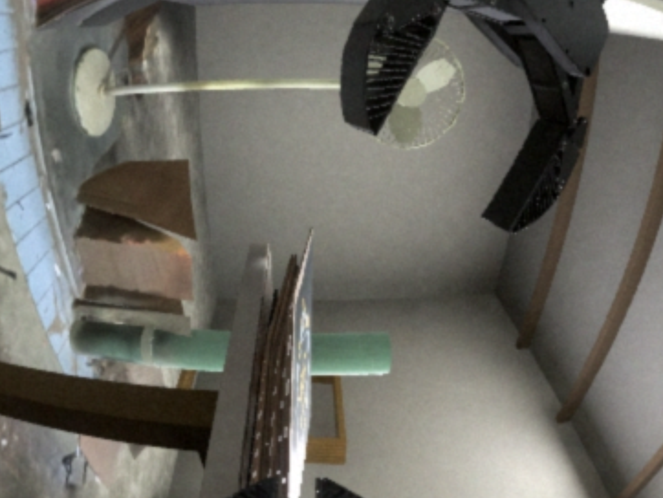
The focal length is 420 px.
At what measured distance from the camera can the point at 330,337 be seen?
4.599 feet

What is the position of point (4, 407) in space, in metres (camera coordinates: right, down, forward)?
(-0.382, 0.202, 0.370)

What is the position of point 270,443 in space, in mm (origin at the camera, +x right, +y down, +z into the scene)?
(-34, 115, 228)

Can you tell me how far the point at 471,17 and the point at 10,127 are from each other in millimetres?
1246

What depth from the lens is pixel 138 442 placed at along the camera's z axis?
0.390 meters

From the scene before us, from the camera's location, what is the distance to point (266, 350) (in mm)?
293

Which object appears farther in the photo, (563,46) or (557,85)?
(557,85)

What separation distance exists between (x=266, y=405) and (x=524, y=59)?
10.44 inches

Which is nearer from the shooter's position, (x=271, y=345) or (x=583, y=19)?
(x=583, y=19)

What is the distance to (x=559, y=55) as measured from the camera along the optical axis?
184 millimetres

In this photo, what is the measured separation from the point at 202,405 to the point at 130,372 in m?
1.433

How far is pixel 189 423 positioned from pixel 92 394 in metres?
0.119

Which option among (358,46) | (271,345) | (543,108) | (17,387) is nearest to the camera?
(358,46)

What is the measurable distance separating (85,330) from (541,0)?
1.583 meters

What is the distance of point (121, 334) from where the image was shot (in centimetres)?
133.3

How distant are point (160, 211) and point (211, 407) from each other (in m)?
1.132

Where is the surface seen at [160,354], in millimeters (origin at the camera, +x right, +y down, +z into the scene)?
(-577, 370, 1326)

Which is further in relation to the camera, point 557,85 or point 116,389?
point 116,389

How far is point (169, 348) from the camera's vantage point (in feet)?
4.360

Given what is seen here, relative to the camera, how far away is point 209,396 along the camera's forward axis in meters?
0.410

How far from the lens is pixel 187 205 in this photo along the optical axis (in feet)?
4.539

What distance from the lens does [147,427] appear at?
1.233ft

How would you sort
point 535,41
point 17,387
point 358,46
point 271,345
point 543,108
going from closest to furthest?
point 358,46
point 535,41
point 543,108
point 271,345
point 17,387
